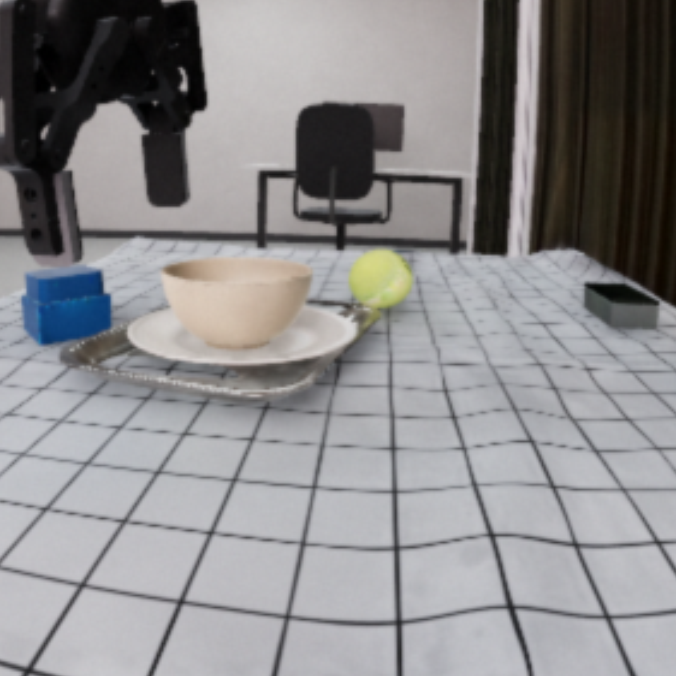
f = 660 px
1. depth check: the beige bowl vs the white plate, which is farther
the white plate
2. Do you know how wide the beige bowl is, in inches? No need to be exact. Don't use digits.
four inches
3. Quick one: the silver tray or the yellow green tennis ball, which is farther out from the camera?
the yellow green tennis ball
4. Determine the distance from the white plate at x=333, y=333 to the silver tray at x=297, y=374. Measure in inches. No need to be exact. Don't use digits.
three inches
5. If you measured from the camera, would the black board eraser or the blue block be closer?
the blue block
